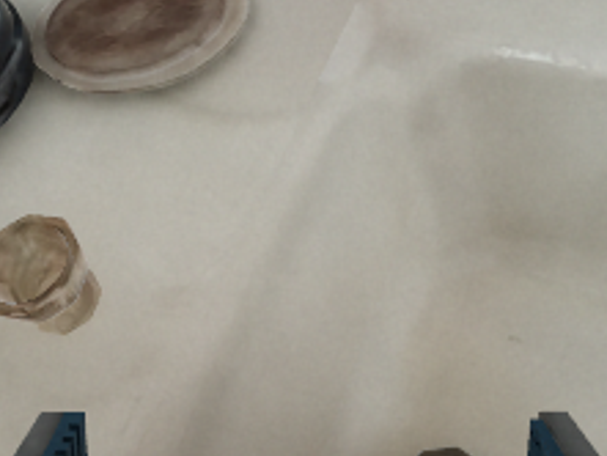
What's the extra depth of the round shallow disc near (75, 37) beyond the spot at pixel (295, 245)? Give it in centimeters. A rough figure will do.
5cm behind.
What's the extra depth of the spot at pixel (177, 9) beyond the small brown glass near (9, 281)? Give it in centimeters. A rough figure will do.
6cm behind.
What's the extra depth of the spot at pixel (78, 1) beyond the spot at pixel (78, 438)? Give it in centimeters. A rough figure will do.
17cm behind.
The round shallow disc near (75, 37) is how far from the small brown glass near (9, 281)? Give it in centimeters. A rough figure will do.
Roughly 12cm in a straight line.
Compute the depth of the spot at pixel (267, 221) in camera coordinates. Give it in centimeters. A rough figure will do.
Approximately 26cm.
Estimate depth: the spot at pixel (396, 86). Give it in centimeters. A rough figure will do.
That's 30cm.
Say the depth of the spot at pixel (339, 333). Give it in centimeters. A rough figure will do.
Depth: 28cm.
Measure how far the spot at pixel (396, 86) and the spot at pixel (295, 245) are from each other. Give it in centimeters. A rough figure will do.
Somewhere around 9cm.
